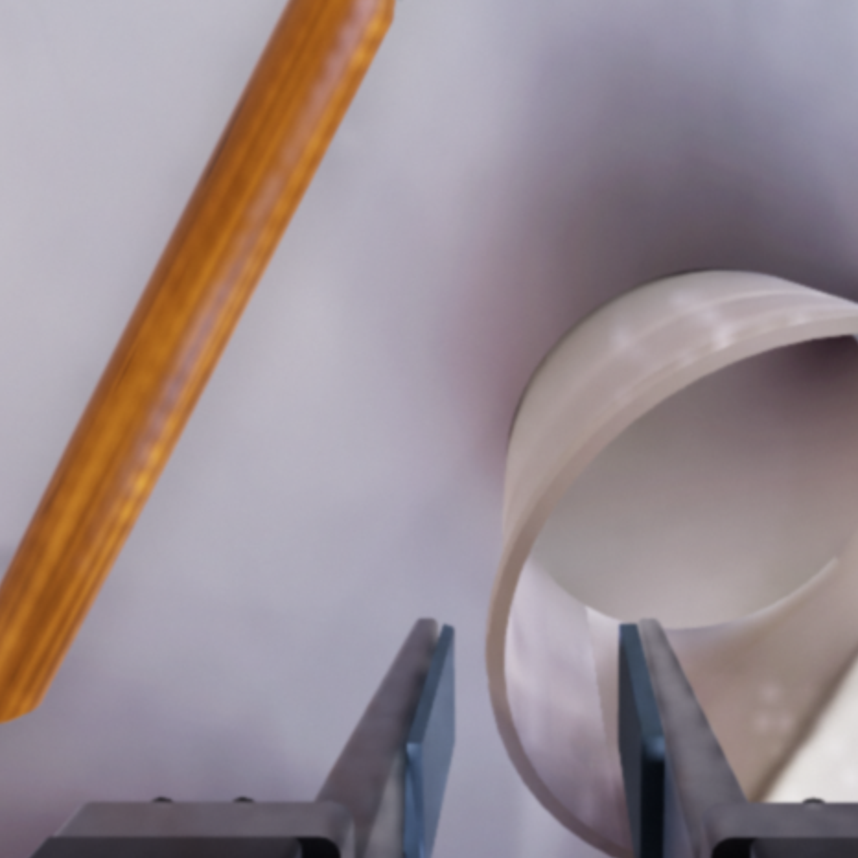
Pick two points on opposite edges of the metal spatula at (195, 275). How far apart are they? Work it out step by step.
True span ≈ 2.0 cm
Endpoints: (158, 257), (248, 302)
Span in pixels = √((248 - 158)² + (302 - 257)²) = 101 px
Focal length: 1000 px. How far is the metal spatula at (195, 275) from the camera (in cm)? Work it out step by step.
Depth = focal length × true span / span in pixels = 1000 × 2.0 / 101 = 19.8 cm
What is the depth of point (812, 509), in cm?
27.2
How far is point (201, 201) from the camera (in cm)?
20.4
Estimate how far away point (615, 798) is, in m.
0.217
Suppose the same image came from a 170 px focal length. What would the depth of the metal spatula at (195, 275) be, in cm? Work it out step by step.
Depth = focal length × true span / span in pixels = 170 × 2.0 / 101 = 3.4 cm
